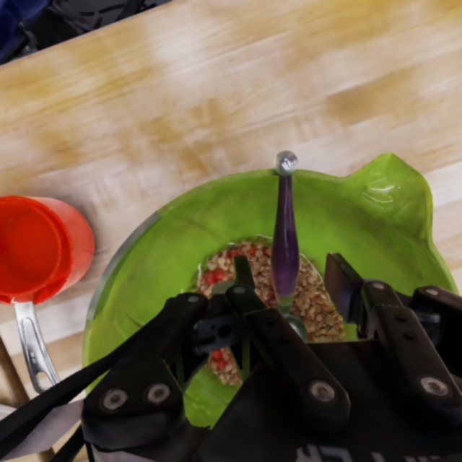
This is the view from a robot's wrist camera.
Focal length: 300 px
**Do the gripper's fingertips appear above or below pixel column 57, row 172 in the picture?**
below

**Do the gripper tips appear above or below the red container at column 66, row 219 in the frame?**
below

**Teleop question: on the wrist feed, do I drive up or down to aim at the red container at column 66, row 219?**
up

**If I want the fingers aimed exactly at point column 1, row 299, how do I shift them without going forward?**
18.2 cm to the left, then 3.1 cm down

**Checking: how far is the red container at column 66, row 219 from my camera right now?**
19.7 cm

